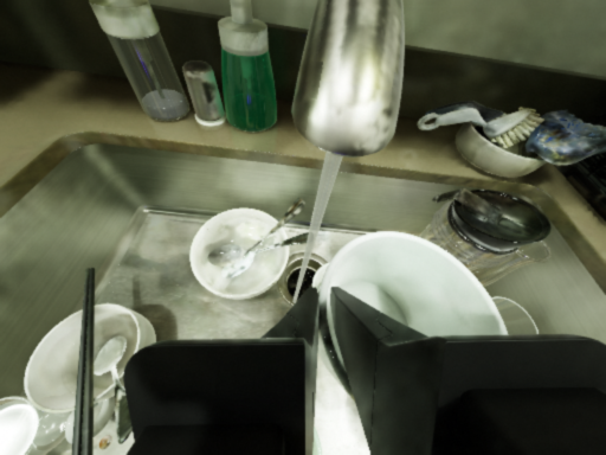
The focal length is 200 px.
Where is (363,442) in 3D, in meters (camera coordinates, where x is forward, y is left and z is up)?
(0.275, -0.084, -0.295)

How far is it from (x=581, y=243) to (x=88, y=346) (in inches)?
25.34

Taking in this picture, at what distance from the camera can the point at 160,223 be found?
16.47 inches

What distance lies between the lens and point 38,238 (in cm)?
26.1

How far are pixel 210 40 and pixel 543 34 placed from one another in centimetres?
50.3

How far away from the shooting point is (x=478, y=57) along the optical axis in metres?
0.318

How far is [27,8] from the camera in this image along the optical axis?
29.0 centimetres

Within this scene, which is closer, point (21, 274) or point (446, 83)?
point (21, 274)

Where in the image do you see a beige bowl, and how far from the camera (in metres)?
[468,148], 0.316 metres

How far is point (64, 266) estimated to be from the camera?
0.292 m

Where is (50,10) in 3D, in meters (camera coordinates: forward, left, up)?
(0.290, 0.366, 0.314)

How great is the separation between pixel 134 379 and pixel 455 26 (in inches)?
19.14

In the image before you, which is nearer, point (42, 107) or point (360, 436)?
point (360, 436)

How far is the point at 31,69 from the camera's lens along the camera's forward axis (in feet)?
1.146

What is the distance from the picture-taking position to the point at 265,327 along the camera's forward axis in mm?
346

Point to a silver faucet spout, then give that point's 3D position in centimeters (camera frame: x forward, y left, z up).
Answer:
(342,66), at (7.6, -1.5, 6.1)

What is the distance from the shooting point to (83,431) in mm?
199

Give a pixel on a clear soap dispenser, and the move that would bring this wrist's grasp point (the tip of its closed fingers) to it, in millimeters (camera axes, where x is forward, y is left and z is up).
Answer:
(146,79), offset (158, 216, 230)

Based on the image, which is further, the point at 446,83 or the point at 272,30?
the point at 446,83

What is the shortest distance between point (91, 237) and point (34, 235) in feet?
0.231
